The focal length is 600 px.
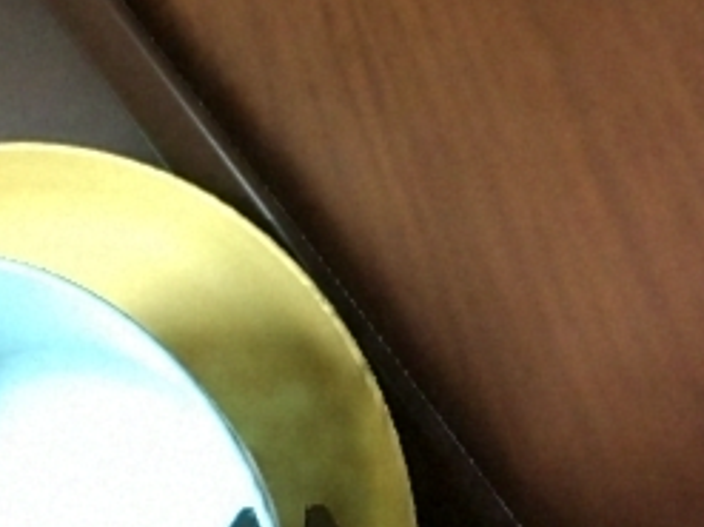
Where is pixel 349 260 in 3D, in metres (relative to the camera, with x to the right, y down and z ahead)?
(-0.003, 0.001, 0.156)

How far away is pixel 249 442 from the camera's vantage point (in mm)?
137

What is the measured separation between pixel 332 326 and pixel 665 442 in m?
0.082

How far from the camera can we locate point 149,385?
12.1 centimetres

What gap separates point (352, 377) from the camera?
0.419 feet

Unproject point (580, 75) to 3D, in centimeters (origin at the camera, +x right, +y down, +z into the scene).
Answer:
(5.2, -4.3, 16.7)

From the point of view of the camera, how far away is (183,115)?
0.145 m

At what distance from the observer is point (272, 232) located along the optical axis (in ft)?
0.451

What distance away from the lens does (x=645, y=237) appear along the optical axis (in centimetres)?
15.7

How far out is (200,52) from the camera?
0.170 m

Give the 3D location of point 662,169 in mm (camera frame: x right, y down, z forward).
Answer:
(70, -20, 161)

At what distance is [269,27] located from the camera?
0.172 meters

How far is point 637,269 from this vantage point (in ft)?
0.509
